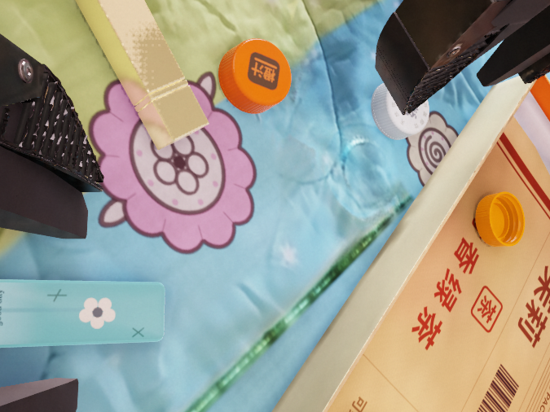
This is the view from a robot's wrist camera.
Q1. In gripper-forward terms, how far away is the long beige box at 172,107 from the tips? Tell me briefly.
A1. Around 1.4 inches forward.

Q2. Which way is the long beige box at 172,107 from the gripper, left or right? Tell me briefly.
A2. Right, judging by the image.

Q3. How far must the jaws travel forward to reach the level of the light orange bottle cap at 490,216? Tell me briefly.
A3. 6.8 inches along the approach axis.

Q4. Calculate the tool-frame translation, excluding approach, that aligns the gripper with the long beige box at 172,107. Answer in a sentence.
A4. Move the gripper 0.7 inches right and 3.0 inches up.

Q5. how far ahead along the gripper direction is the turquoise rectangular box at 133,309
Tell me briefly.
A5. Close to 1.3 inches.

